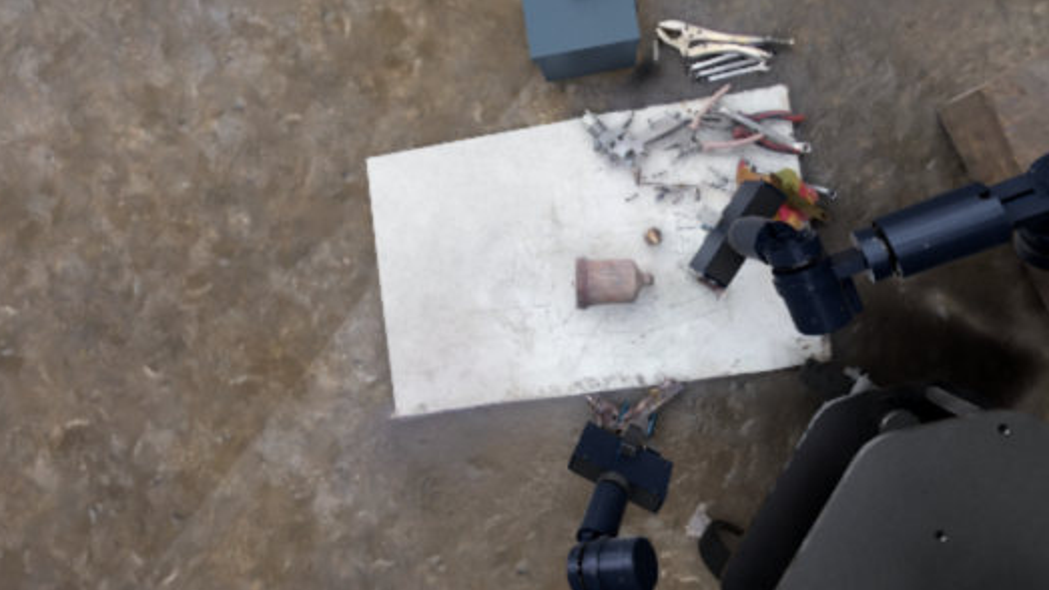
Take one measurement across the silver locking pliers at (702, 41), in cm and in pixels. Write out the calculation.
Actual size: about 20.9 cm
Edges: (658, 35), (767, 52)
Size in pixels = sqrt((767 - 658)^2 + (52 - 35)^2) = 110 px
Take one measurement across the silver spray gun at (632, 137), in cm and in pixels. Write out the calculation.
Actual size: about 19.4 cm
Edges: (594, 148), (691, 121)
Size in pixels = sqrt((691 - 594)^2 + (148 - 121)^2) = 101 px
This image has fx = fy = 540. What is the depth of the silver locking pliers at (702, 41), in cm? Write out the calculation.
Distance = focal length * actual size / size in pixels = 540 * 20.9 / 110 = 102.6 cm
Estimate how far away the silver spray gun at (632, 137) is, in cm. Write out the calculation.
Distance = focal length * actual size / size in pixels = 540 * 19.4 / 101 = 103.7 cm
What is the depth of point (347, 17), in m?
1.114
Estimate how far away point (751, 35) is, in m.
1.041
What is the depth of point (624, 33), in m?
0.906
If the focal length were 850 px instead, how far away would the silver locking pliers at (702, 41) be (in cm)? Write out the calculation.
Distance = focal length * actual size / size in pixels = 850 * 20.9 / 110 = 161.5 cm
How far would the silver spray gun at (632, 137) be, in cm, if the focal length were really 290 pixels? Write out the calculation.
Distance = focal length * actual size / size in pixels = 290 * 19.4 / 101 = 55.7 cm
